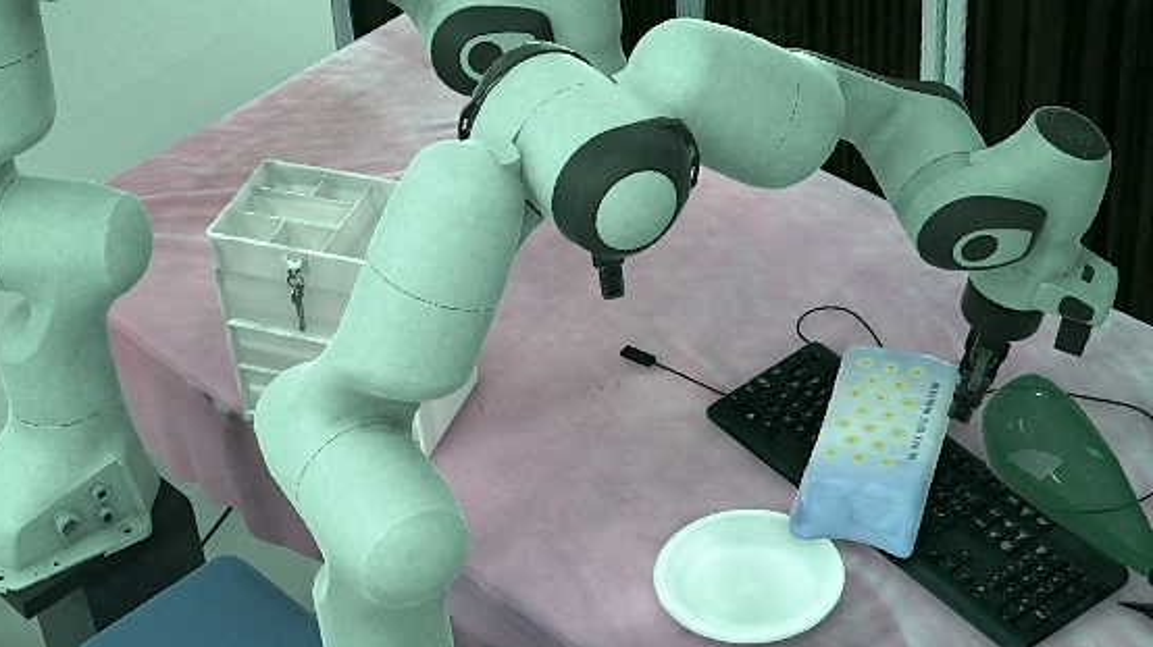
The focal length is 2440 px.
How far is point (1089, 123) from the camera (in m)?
2.07
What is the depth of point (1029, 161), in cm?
204.0
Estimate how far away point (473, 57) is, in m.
2.16
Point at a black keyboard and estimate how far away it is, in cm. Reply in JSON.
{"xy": [1004, 571], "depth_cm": 228.0}
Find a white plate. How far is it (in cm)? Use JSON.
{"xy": [739, 566], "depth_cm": 234.0}
